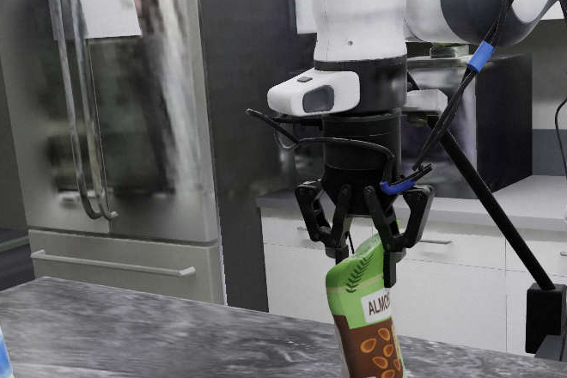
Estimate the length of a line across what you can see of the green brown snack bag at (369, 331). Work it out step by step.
Real span ~ 6.4 cm
Endpoints: (336, 338), (395, 326)
Apparent span = sqrt((395 - 336)**2 + (338 - 326)**2) = 60 px
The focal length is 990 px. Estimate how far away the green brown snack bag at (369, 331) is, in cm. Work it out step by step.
Depth = focal length * real span / apparent span = 990 * 6.4 / 60 = 105.6 cm
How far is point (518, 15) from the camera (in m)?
0.877
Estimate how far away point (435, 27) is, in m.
0.924
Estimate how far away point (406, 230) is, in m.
0.958
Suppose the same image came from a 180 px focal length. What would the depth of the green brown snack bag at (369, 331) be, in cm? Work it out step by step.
Depth = focal length * real span / apparent span = 180 * 6.4 / 60 = 19.2 cm
